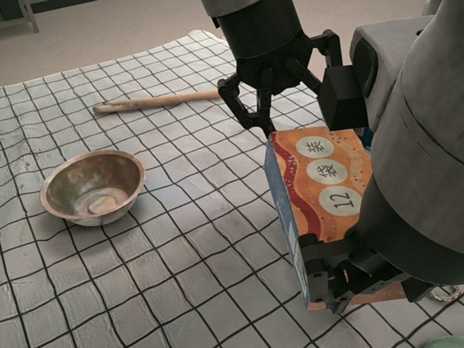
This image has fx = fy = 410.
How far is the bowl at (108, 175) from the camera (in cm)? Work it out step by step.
Real span: about 12.9 cm
Opposite edges: (41, 187), (141, 187)
Span in the image = 141 - 41 = 100 px
Depth = focal length * real span / span in the image = 410 * 12.9 / 100 = 52.9 cm
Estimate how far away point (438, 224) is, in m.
0.16
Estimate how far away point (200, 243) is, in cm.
49.5
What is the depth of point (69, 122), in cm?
72.7
